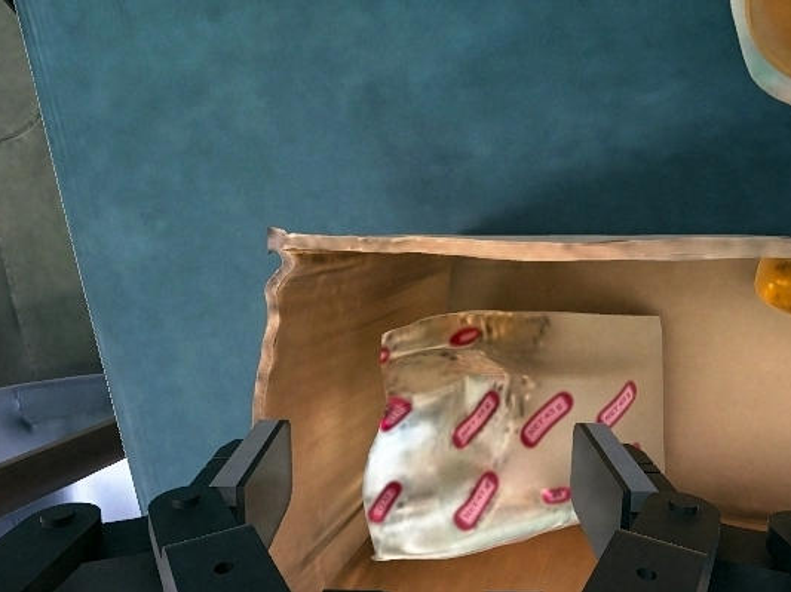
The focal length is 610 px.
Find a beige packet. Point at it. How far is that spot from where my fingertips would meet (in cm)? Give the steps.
Where the fingertips would meet: pixel (431, 457), depth ~ 15.1 cm
Beige packet: pixel (451, 411), depth ~ 20.2 cm
Ahead = object depth - fingertip depth = 20.2 - 15.1 = 5.1 cm
Right of the fingertips ~ 0.8 cm
Down from the fingertips ~ -0.2 cm
Straight-line distance = sqrt(ahead**2 + right**2 + down**2) = sqrt(5.1**2 + 0.8**2 + (-0.2)**2) = 5.2 cm
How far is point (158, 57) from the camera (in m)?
0.358
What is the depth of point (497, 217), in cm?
29.8
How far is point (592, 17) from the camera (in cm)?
26.8
